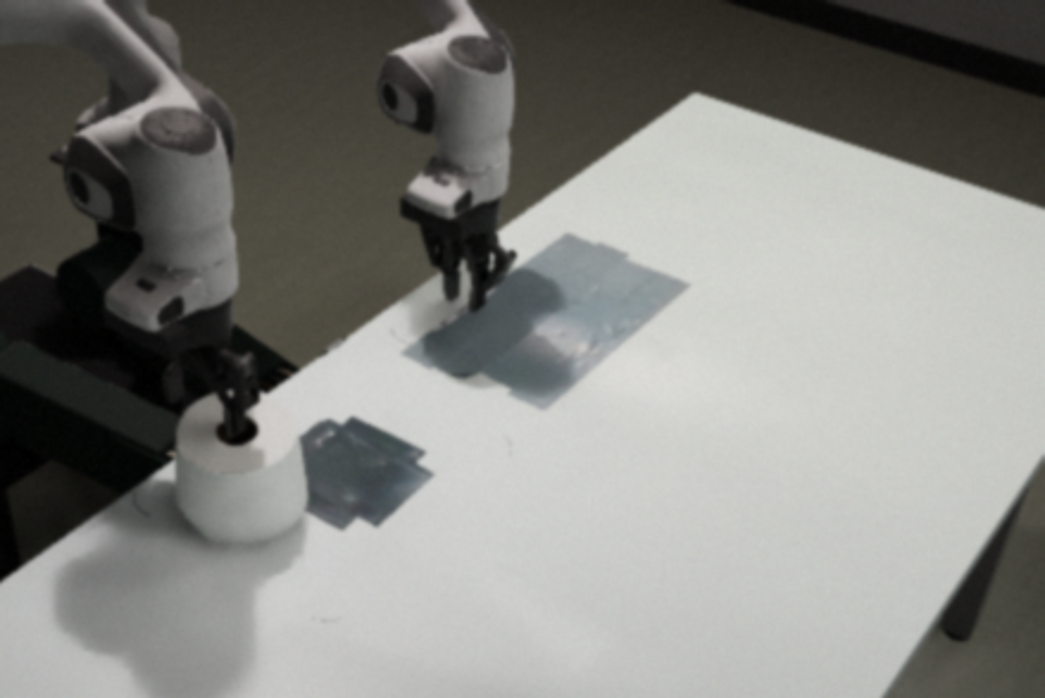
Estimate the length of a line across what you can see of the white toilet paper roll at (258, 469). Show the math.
Actual span: about 13.1 cm
Opposite edges: (176, 469), (304, 469)
Span in pixels = 304 - 176 = 128 px
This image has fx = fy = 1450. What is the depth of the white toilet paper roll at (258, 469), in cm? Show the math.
Distance = focal length * actual span / span in pixels = 1450 * 13.1 / 128 = 148.4 cm
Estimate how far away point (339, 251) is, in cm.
331.2
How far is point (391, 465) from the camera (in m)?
1.606
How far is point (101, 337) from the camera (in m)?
2.326
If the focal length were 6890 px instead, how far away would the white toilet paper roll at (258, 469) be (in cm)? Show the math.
Distance = focal length * actual span / span in pixels = 6890 * 13.1 / 128 = 705.1 cm
